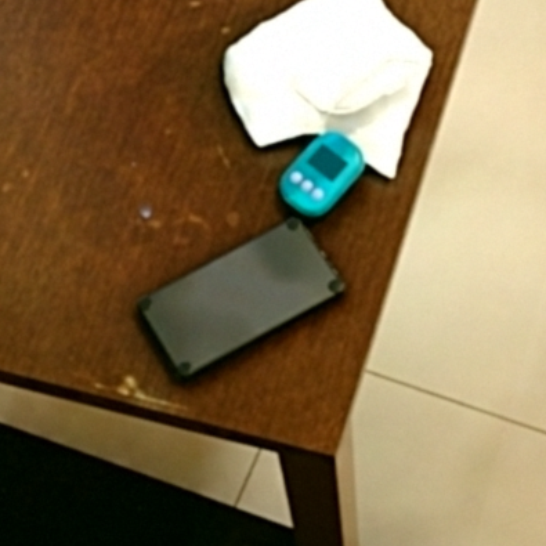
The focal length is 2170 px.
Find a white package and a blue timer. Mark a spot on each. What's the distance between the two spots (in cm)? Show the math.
White package: pixel (329, 36), depth ≈ 188.9 cm
Blue timer: pixel (336, 159), depth ≈ 181.8 cm
Difference in the image plane ≈ 10.5 cm
Depth difference = 188.9 - 181.8 = 7.1 cm
Straight-line distance = √(difference in the image plane² + depth difference²) = √(10.5² + 7.1²) = 12.7 cm
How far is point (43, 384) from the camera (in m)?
1.762
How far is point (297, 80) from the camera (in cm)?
186.7
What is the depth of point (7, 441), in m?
2.522
